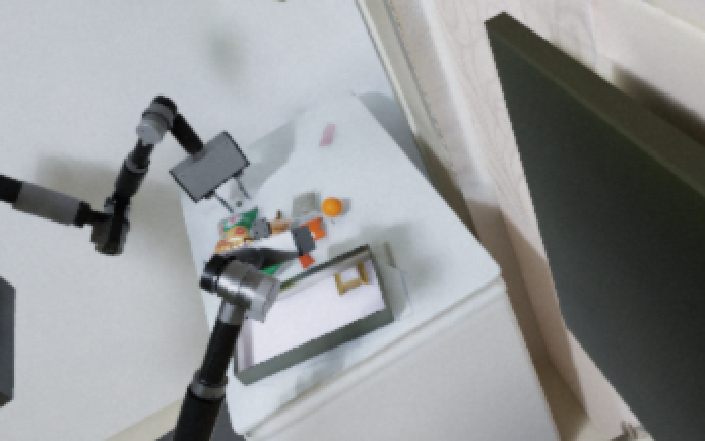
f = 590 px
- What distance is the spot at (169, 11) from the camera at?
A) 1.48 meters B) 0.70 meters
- A
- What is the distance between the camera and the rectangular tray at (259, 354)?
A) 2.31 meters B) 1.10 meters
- B
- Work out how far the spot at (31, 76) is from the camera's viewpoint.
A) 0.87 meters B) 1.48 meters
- B
